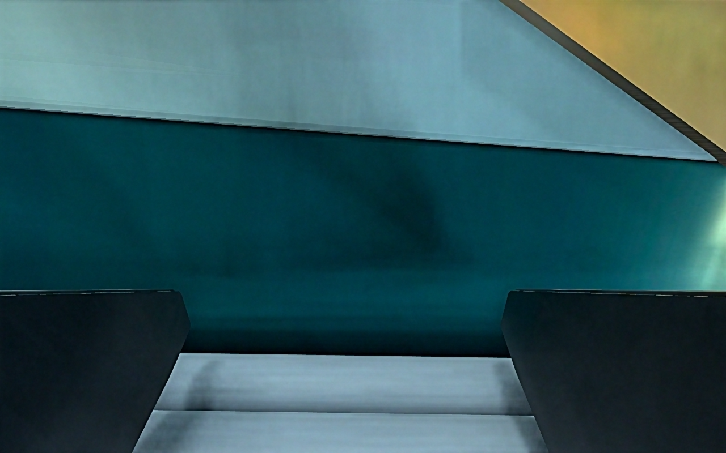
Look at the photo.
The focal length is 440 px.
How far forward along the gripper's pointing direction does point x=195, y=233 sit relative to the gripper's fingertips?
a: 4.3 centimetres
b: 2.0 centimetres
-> b
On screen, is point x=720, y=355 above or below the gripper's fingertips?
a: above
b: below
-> b
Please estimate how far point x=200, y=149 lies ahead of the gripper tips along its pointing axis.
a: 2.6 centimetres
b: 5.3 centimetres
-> a
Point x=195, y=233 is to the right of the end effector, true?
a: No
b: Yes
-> a
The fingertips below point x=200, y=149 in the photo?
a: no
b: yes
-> b
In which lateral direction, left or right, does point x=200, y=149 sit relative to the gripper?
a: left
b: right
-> a
